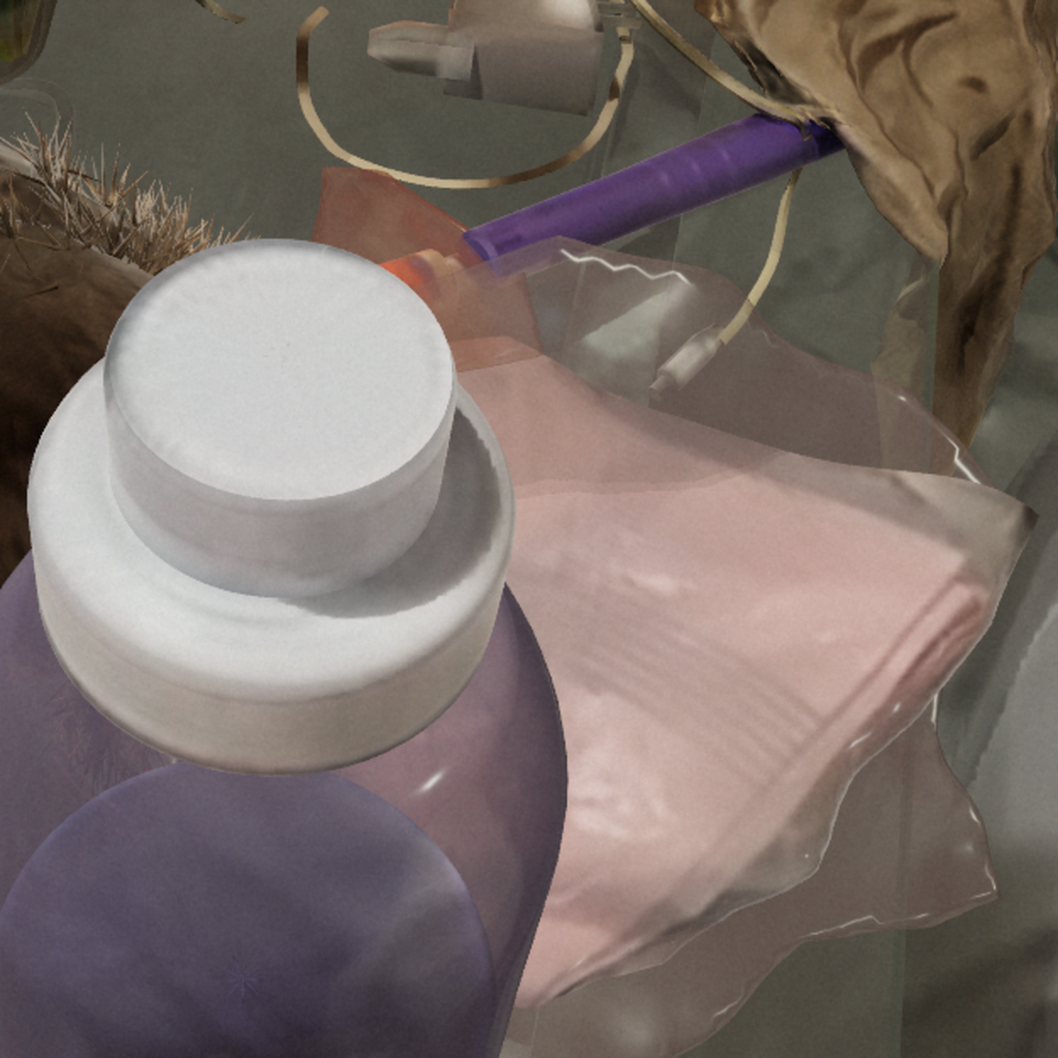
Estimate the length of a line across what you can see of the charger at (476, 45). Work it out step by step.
True span ≈ 6.9 cm
Edges: (369, 33), (600, 59)
Span in the image = √((600 - 369)² + (59 - 33)²) = 232 px
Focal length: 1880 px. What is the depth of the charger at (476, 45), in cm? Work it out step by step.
Distance = focal length × true span / span in the image = 1880 × 6.9 / 232 = 55.9 cm
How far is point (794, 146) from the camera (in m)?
0.547
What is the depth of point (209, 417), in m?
0.157
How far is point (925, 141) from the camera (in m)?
0.547
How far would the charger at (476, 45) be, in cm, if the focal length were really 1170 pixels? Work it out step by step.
Distance = focal length × true span / span in the image = 1170 × 6.9 / 232 = 34.8 cm
